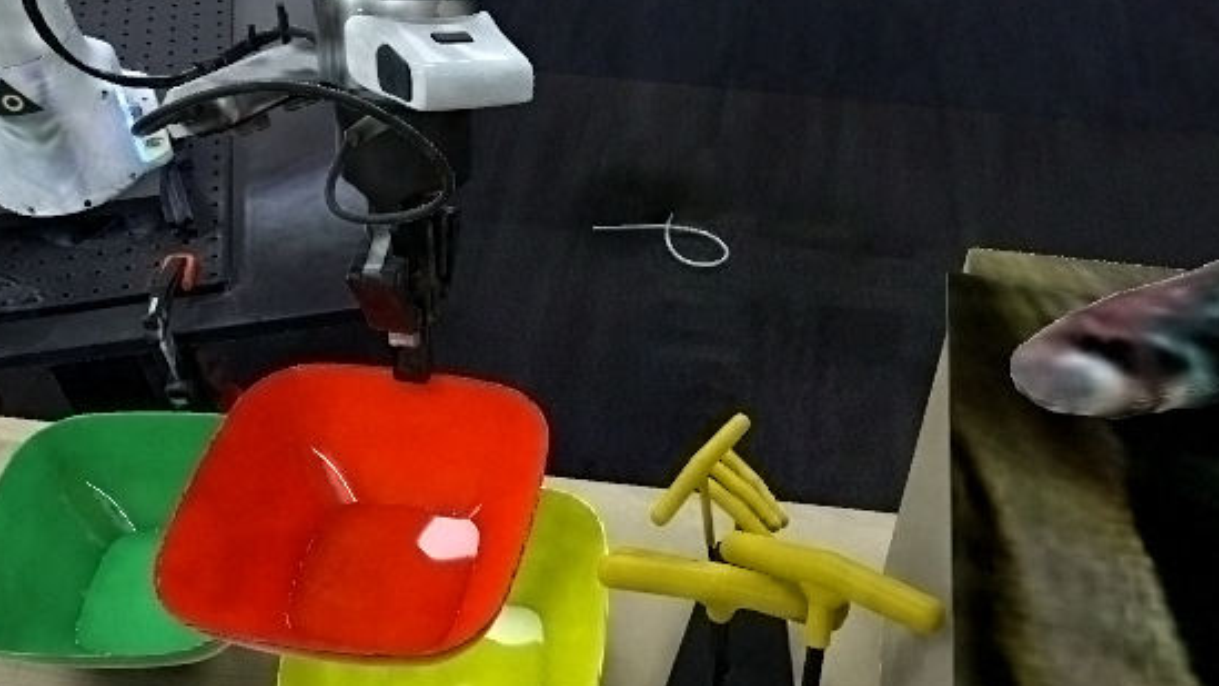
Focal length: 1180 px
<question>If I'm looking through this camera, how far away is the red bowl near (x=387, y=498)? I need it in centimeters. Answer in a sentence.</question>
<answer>Measured from the camera, the red bowl near (x=387, y=498) is 75.8 cm away.</answer>
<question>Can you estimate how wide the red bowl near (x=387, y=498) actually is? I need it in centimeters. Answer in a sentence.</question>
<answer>The real-world width of the red bowl near (x=387, y=498) is close to 19.4 cm.</answer>
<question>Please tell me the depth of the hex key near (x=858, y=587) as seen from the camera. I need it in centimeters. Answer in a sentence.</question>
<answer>The estimated depth of the hex key near (x=858, y=587) from the camera is 57.0 cm.</answer>
